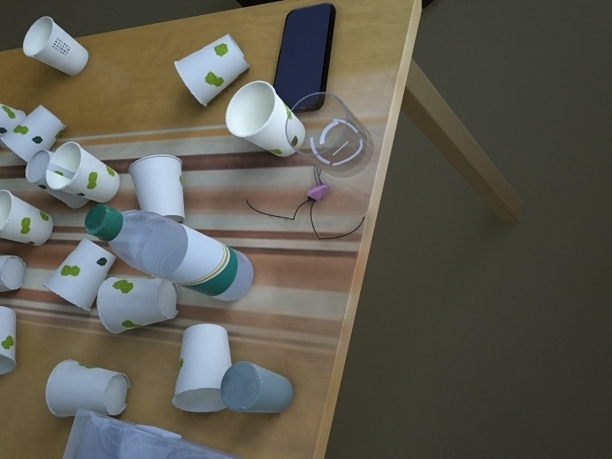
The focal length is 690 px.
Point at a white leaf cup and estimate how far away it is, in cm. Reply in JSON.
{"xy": [73, 381], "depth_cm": 85.5}
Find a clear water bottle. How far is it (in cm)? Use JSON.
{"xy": [205, 276], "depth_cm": 76.0}
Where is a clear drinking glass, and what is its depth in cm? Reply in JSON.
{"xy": [346, 140], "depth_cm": 74.2}
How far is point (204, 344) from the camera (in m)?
0.78
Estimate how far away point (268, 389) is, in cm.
71.0
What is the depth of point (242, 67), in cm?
93.6
